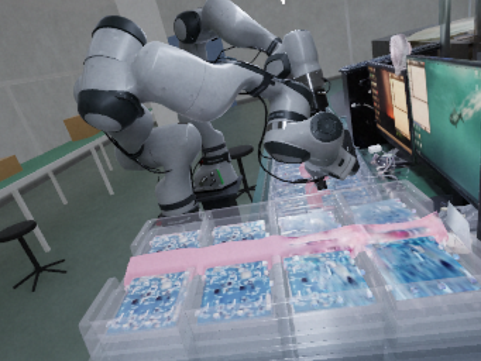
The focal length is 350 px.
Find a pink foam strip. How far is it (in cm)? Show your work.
Position in the image: (302, 247)
Opposite edges: (127, 269), (445, 228)
Size in the image = sqrt((445 - 127)^2 + (269 - 228)^2) = 321 px
Physical size ≈ 55.2 cm
Distance from the camera = focal length * physical size / size in the image = 350 * 55.2 / 321 = 60.2 cm
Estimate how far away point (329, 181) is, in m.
1.303
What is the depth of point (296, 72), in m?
1.076
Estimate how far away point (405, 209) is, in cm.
67.3
